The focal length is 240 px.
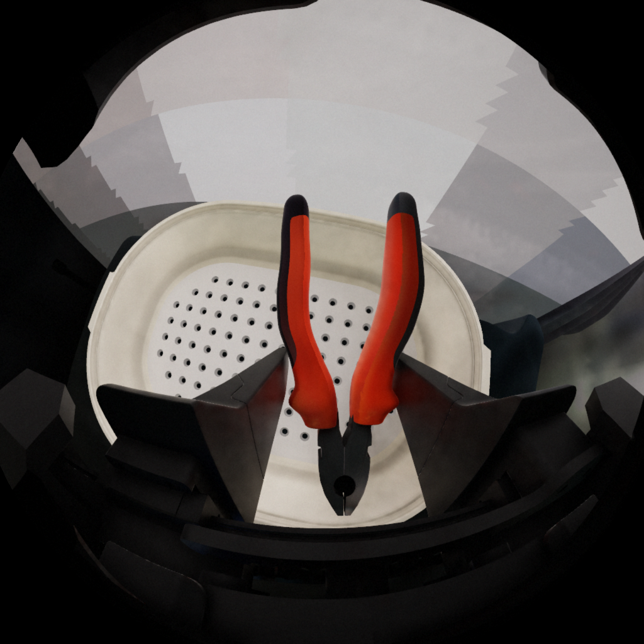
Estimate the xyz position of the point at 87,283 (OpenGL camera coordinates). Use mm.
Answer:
(-731, 119, -500)

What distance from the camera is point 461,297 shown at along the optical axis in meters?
0.161

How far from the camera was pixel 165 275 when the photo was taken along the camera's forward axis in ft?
0.657

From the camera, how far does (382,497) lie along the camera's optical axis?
132 millimetres

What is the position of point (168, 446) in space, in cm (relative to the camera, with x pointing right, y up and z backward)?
(-3.2, -2.6, -3.9)

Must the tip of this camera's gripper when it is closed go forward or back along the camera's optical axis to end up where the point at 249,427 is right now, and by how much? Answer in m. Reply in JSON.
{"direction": "back", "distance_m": 0.051}

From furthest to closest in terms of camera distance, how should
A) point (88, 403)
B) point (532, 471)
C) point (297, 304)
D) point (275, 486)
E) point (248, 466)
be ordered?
1. point (88, 403)
2. point (275, 486)
3. point (297, 304)
4. point (248, 466)
5. point (532, 471)

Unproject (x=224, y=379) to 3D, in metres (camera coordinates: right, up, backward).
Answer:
(-0.079, -0.047, -0.182)

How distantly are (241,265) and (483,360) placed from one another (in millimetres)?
217

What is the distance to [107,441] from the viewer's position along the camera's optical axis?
0.512 ft

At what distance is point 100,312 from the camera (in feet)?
0.478

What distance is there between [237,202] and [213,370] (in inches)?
5.50

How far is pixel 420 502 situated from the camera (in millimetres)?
115

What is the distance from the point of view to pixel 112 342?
156 mm

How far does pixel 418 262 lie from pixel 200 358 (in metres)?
0.179

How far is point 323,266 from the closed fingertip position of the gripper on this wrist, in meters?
0.122

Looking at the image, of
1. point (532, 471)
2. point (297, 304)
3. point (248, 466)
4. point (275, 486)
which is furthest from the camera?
point (275, 486)

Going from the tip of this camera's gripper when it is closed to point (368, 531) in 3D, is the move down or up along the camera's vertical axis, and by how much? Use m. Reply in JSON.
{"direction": "down", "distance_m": 0.024}

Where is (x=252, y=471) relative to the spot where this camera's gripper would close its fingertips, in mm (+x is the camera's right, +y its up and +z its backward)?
(-27, -27, 50)

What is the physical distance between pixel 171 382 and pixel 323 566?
203 millimetres

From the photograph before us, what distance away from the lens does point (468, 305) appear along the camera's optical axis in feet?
0.514

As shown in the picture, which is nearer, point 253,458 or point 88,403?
point 253,458

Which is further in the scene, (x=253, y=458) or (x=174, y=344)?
(x=174, y=344)

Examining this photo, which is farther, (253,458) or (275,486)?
(275,486)

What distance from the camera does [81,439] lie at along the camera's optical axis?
15.2cm

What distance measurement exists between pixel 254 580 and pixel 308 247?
27.5cm

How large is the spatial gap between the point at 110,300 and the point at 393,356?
0.735 ft
